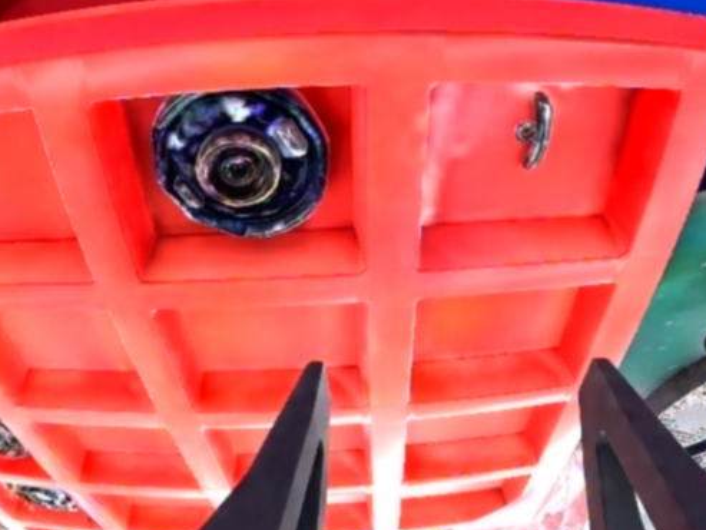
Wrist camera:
The camera sees the curved metallic connector at column 543, row 99 at a depth of 14 centimetres.
The camera sees the spot at column 132, row 391 at a depth of 22 centimetres.
The camera sees the spot at column 373, row 66 at a depth of 12 centimetres.
